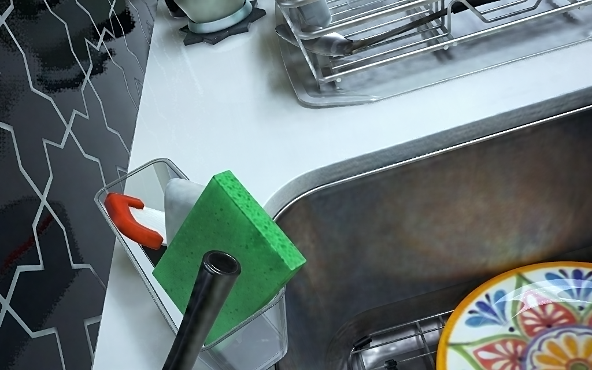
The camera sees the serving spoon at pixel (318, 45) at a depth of 67.8 centimetres.
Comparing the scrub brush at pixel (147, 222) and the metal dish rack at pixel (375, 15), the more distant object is the metal dish rack.
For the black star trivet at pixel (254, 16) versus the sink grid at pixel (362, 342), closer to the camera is the sink grid.
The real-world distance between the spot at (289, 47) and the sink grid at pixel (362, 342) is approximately 37.7 centimetres.
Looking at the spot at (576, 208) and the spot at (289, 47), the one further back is the spot at (289, 47).
